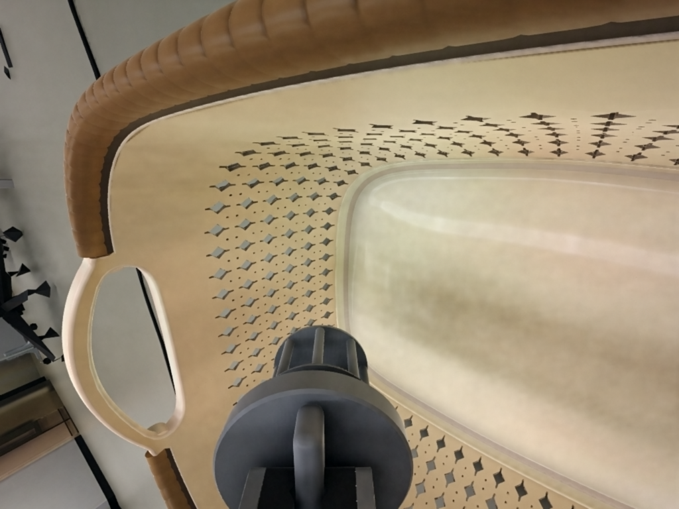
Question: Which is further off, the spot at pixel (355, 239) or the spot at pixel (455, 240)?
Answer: The spot at pixel (355, 239).

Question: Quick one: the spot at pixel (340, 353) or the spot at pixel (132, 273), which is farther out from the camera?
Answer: The spot at pixel (132, 273).

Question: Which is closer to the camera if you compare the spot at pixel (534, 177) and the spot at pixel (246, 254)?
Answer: The spot at pixel (534, 177).

